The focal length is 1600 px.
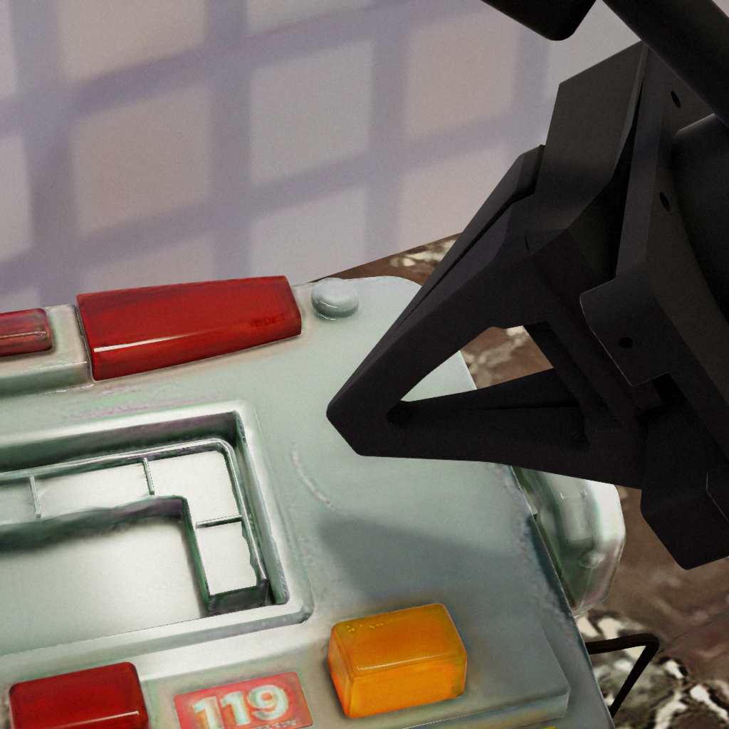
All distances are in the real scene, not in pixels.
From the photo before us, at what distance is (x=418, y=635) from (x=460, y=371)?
0.091m

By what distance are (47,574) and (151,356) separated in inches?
2.37

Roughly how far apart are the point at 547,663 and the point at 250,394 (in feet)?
0.330

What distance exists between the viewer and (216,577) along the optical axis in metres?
0.373

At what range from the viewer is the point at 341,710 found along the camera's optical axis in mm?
348

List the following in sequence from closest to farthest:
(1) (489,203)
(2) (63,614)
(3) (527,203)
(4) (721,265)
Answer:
(4) (721,265)
(3) (527,203)
(1) (489,203)
(2) (63,614)

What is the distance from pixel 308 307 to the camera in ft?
1.392

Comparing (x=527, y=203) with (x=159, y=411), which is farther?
(x=159, y=411)

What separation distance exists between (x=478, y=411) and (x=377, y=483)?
0.140 ft

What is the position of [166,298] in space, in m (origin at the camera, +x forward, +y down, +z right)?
(0.412, -0.017, -0.051)

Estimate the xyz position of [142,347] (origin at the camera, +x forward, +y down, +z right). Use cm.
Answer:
(39.9, -0.4, -5.5)

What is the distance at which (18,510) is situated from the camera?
377 millimetres

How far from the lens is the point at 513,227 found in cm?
31.2

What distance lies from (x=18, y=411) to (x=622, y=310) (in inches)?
6.85

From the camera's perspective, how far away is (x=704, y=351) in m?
0.281

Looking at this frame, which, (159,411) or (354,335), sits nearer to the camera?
(159,411)

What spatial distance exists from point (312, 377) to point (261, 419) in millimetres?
20

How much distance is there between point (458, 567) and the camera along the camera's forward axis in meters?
0.378

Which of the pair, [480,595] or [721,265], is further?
[480,595]

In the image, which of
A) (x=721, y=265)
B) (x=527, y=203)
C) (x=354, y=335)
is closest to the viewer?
(x=721, y=265)

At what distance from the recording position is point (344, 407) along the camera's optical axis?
0.361 meters

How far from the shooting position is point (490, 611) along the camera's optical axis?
14.63 inches

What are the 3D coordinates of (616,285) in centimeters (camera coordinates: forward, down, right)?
(27.5, -1.4, 4.3)
